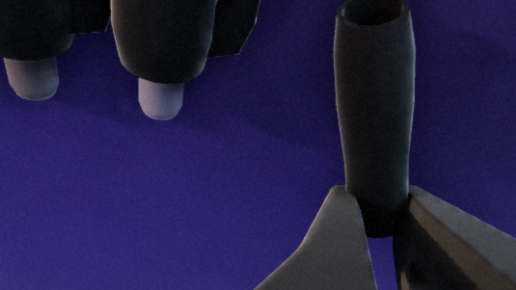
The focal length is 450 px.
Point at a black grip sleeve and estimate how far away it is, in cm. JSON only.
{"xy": [377, 43], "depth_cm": 5.1}
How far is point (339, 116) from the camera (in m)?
0.062
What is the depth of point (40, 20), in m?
0.052
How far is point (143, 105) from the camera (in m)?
0.063
